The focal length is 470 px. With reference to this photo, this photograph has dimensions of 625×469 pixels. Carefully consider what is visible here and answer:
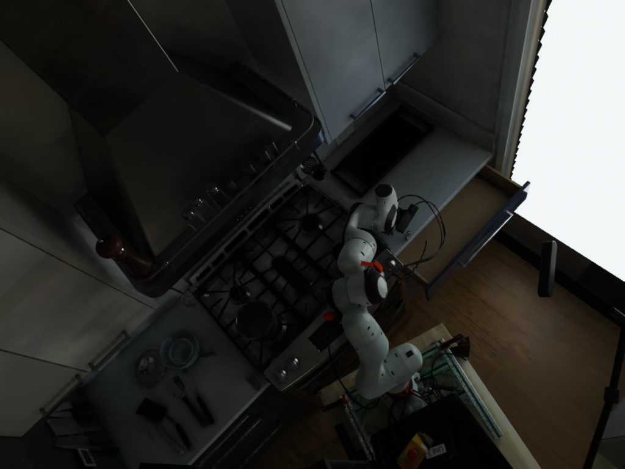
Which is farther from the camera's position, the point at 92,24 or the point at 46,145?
the point at 46,145

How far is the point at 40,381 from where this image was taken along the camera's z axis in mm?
1517

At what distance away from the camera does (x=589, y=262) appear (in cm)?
250.5

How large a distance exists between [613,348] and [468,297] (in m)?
0.77

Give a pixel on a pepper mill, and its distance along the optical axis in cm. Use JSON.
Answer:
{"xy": [108, 251], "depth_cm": 122.0}

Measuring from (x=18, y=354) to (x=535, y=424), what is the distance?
237.7 centimetres

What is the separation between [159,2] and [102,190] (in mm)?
583

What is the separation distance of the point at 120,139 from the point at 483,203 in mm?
1679

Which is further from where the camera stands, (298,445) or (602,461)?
(298,445)

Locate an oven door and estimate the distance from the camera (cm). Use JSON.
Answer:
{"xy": [403, 304], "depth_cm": 244.9}

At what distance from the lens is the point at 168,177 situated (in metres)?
1.36

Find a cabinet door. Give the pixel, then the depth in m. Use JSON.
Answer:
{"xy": [44, 302], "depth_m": 1.333}

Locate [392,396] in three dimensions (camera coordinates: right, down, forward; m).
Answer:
(0.305, 0.619, 1.813)

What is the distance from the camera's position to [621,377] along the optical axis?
2.45m

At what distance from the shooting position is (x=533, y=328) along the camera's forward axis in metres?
2.66

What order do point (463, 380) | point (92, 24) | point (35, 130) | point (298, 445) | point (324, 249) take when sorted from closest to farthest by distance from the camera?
point (92, 24) < point (35, 130) < point (463, 380) < point (324, 249) < point (298, 445)

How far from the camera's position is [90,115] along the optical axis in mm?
1187

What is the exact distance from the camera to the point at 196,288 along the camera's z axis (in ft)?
7.43

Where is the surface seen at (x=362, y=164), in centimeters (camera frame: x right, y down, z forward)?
(24.2, -34.0, 230.2)

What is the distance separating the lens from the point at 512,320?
2.70m
